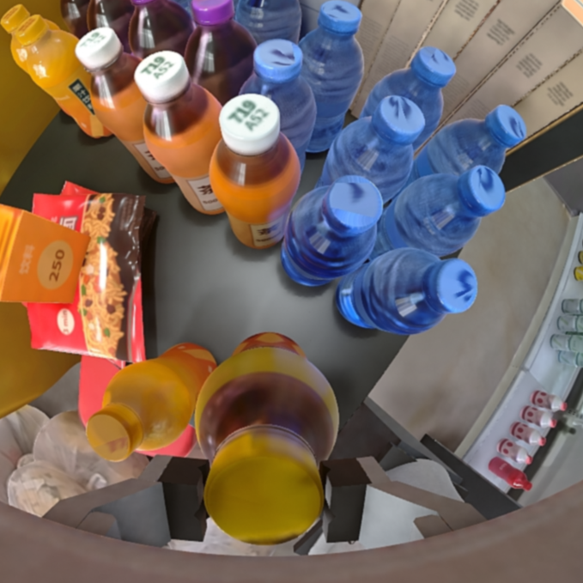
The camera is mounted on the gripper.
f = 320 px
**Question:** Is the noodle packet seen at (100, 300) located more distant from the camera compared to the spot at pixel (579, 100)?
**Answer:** Yes

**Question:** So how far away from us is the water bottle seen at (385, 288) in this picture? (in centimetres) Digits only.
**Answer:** 21.3

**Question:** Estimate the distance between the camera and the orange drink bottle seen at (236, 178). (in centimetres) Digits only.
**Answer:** 18.3

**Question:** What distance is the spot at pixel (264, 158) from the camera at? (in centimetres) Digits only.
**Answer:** 17.2

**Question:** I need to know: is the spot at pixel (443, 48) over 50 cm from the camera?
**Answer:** No

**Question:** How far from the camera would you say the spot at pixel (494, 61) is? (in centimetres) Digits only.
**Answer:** 18.6

